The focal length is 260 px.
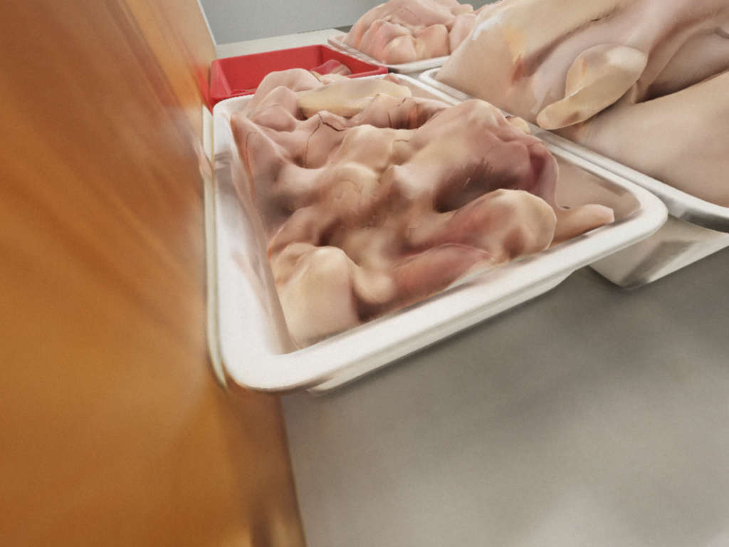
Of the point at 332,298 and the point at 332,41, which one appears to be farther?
the point at 332,41

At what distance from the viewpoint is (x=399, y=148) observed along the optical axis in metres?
0.165

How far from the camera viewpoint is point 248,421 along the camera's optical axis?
0.120 metres

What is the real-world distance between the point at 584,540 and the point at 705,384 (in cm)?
14.1

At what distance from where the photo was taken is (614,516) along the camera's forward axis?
0.458ft

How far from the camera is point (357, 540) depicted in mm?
140

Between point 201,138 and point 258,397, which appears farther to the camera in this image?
point 201,138

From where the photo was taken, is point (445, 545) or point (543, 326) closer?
point (445, 545)

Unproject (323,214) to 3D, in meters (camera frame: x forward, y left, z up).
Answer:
(0.170, 0.027, 0.039)

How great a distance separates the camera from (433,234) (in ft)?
0.526

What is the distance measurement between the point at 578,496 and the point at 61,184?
0.842 ft

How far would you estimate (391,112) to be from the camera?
19.1 centimetres

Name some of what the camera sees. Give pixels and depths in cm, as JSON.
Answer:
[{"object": "chicken leg", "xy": [602, 77], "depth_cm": 18.1}]

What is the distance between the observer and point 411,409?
0.588ft

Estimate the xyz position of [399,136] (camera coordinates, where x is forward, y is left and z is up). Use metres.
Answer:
(0.165, -0.022, 0.087)

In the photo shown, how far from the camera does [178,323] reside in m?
0.092

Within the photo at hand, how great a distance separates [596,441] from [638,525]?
38 mm

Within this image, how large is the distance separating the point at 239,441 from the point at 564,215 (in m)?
0.219
